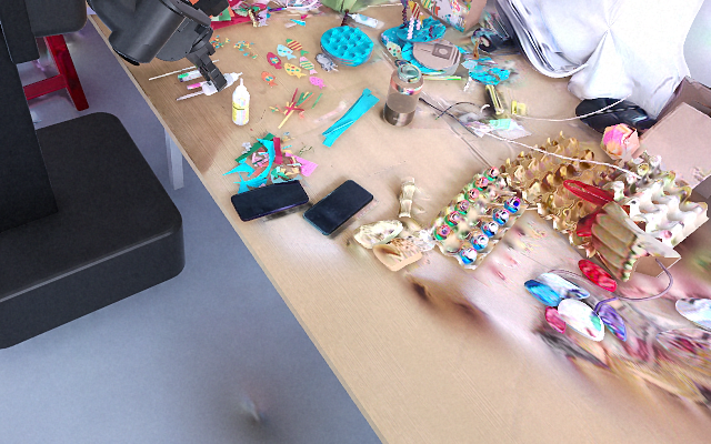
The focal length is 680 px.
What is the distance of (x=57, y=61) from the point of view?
2.462m

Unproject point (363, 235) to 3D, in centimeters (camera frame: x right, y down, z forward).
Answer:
(1.8, 3.0, 147.8)

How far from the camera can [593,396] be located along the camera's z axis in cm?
133.1

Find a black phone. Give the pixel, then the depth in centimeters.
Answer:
(349,202), 154.6 centimeters

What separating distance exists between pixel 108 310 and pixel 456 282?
119.5 centimetres

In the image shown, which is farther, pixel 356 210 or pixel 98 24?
pixel 98 24

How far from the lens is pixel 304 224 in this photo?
1.499 m

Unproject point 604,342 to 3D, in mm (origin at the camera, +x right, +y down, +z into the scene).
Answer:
(518, 251, 1417)

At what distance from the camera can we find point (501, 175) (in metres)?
1.663

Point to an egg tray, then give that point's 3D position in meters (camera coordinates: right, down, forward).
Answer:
(488, 224), at (0.298, 0.006, 1.529)

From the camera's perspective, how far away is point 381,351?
4.349 feet

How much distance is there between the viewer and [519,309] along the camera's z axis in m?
1.439

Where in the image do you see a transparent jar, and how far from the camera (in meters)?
(409, 97), 1.669 meters

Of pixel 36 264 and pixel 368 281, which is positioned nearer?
pixel 368 281

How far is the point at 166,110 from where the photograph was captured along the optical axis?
1.662 metres

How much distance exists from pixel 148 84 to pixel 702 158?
1380mm

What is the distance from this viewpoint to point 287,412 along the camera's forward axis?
6.547 feet

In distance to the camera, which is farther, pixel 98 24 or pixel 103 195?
pixel 103 195

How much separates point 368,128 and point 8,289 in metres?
1.022

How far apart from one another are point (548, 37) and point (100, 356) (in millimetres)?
1630
